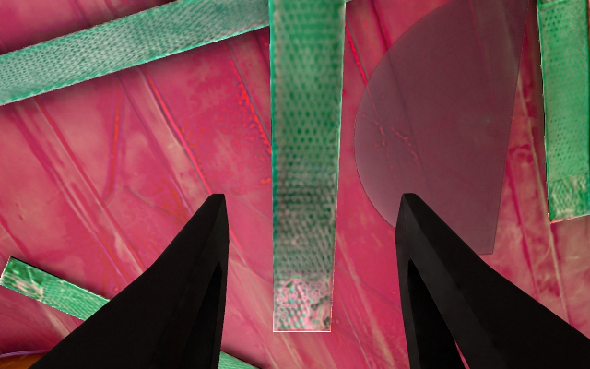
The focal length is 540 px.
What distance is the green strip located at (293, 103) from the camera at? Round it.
0.11 metres
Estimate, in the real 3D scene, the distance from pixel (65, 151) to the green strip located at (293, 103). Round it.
0.11 metres
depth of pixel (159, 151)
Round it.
0.19 metres
